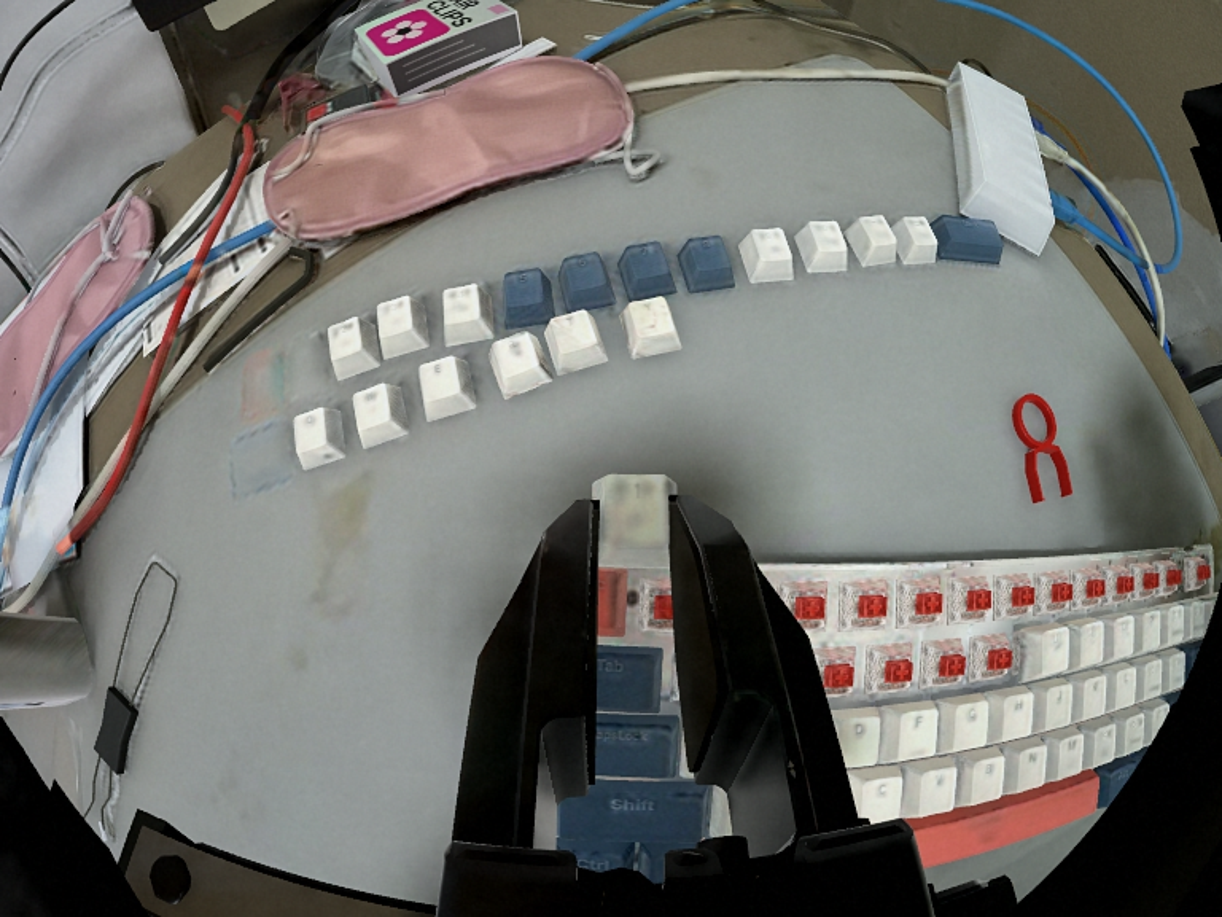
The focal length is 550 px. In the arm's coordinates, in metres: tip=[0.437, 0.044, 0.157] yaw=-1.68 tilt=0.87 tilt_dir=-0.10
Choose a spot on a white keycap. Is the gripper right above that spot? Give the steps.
White keycap: pixel (576, 339)
Going straight down, the gripper lands at: (630, 540)
Error right in the picture: about -0.017 m
Error up in the picture: about 0.065 m
Picture right, in the arm's axes = (cos(yaw), sin(yaw)) = (cos(-1.68), sin(-1.68)) = (-0.109, -0.994)
Picture up, in the arm's axes = (-sin(yaw), cos(yaw)) = (0.994, -0.109)
Move = error right * picture right + error up * picture up = -0.017 * (-0.109, -0.994) + 0.065 * (0.994, -0.109) = (0.066, 0.010) m
Goal = tip + move = (0.437, 0.044) + (0.066, 0.010) = (0.503, 0.054) m
Length of the move = sqrt(0.066^2 + 0.010^2) = 0.067 m
Lined up (within 0.02 m)? 0.067 >= 0.02, so no
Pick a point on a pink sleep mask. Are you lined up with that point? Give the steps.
Pink sleep mask: pixel (509, 102)
Going straight down, the gripper lands at: (630, 540)
Error right in the picture: about -0.052 m
Error up in the picture: about 0.187 m
Picture right, in the arm's axes = (cos(yaw), sin(yaw)) = (cos(-1.68), sin(-1.68)) = (-0.109, -0.994)
Picture up, in the arm's axes = (-sin(yaw), cos(yaw)) = (0.994, -0.109)
Move = error right * picture right + error up * picture up = -0.052 * (-0.109, -0.994) + 0.187 * (0.994, -0.109) = (0.192, 0.031) m
Goal = tip + move = (0.437, 0.044) + (0.192, 0.031) = (0.629, 0.075) m
Length of the move = sqrt(0.192^2 + 0.031^2) = 0.194 m
Lined up (within 0.02 m)? 0.194 >= 0.02, so no
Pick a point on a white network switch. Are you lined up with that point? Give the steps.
White network switch: pixel (990, 142)
Going straight down, the gripper lands at: (630, 540)
Error right in the picture: about 0.182 m
Error up in the picture: about 0.184 m
Picture right, in the arm's axes = (cos(yaw), sin(yaw)) = (cos(-1.68), sin(-1.68)) = (-0.109, -0.994)
Picture up, in the arm's axes = (-sin(yaw), cos(yaw)) = (0.994, -0.109)
Move = error right * picture right + error up * picture up = 0.182 * (-0.109, -0.994) + 0.184 * (0.994, -0.109) = (0.163, -0.201) m
Goal = tip + move = (0.437, 0.044) + (0.163, -0.201) = (0.600, -0.157) m
Length of the move = sqrt(0.163^2 + (-0.201)^2) = 0.259 m
Lined up (within 0.02 m)? 0.259 >= 0.02, so no
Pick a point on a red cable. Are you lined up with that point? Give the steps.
Red cable: pixel (196, 261)
Going straight down, the gripper lands at: (630, 540)
Error right in the picture: about -0.189 m
Error up in the picture: about 0.112 m
Picture right, in the arm's axes = (cos(yaw), sin(yaw)) = (cos(-1.68), sin(-1.68)) = (-0.109, -0.994)
Picture up, in the arm's axes = (-sin(yaw), cos(yaw)) = (0.994, -0.109)
Move = error right * picture right + error up * picture up = -0.189 * (-0.109, -0.994) + 0.112 * (0.994, -0.109) = (0.132, 0.176) m
Goal = tip + move = (0.437, 0.044) + (0.132, 0.176) = (0.569, 0.220) m
Length of the move = sqrt(0.132^2 + 0.176^2) = 0.220 m
Lined up (within 0.02 m)? 0.220 >= 0.02, so no
